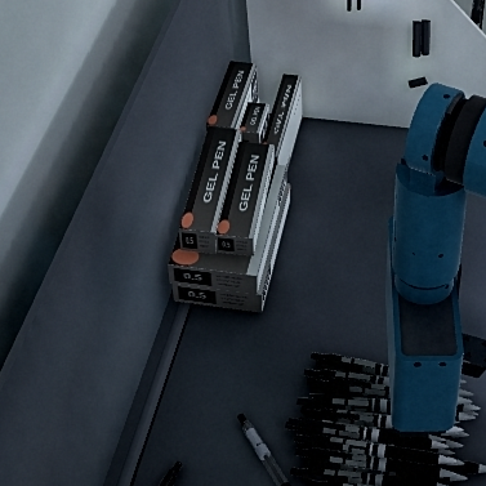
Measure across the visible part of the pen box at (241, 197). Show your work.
Physical span ≈ 4.1 cm
Opposite edges: (225, 194), (265, 202)
Span in pixels = √((265 − 225)² + (202 − 194)²) = 41 px
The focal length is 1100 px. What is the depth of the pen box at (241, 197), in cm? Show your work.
Depth = focal length × physical span / span in pixels = 1100 × 4.1 / 41 = 110.0 cm
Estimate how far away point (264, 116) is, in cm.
116.8
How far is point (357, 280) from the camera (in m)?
1.118
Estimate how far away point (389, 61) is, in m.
1.217
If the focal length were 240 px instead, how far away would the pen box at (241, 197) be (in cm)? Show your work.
Depth = focal length × physical span / span in pixels = 240 × 4.1 / 41 = 24.0 cm
